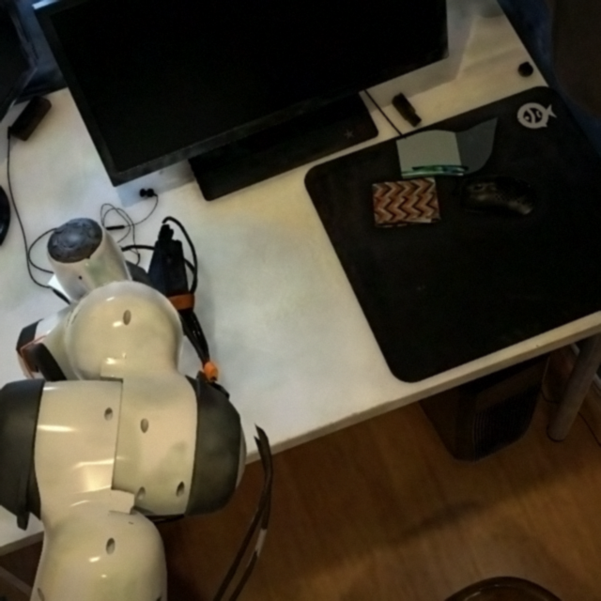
Give me the range from the camera to the black computer mouse at (507, 198).
=> 5.1 ft.
Camera-to-zigzag patterned square at (417, 208) range?
=> 5.2 ft.
The spot at pixel (346, 504) or the black adapter at (42, 106), which one's closer?
=> The black adapter at (42, 106).
Work out whether the dark memory stick at (408, 111) or the spot at pixel (400, 441) is the more distant one.
=> The spot at pixel (400, 441).
Tell me the depth offset from the spot at pixel (373, 412) to the spot at pixel (534, 454).
=> 2.3 ft.
Find the depth of the grey flat sheet at (427, 147).
=> 5.3 ft.
